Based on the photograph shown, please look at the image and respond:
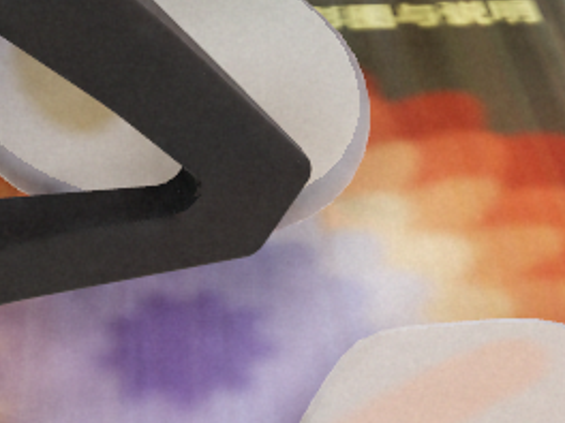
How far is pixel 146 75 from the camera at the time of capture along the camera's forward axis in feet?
0.435

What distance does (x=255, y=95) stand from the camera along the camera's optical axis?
0.181 metres

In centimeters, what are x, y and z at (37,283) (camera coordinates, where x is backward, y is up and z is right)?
(-14.5, -0.8, -2.7)

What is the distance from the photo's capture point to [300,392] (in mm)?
169

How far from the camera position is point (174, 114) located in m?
0.138

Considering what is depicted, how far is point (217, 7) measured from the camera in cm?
19.9

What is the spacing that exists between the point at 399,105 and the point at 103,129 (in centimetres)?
6.0

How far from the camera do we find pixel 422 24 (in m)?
0.236

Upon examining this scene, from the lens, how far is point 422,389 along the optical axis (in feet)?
0.536

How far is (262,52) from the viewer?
0.190 m

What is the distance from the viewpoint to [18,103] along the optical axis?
177 millimetres

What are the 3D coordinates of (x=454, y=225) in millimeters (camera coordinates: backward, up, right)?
(-193, -2, 25)

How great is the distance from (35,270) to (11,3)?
38 millimetres

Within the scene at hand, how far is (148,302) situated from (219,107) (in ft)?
0.157

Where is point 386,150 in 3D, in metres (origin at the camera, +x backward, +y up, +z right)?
(-0.207, 0.010, 0.016)

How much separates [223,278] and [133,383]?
0.072 ft

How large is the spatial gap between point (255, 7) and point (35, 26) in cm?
8.5
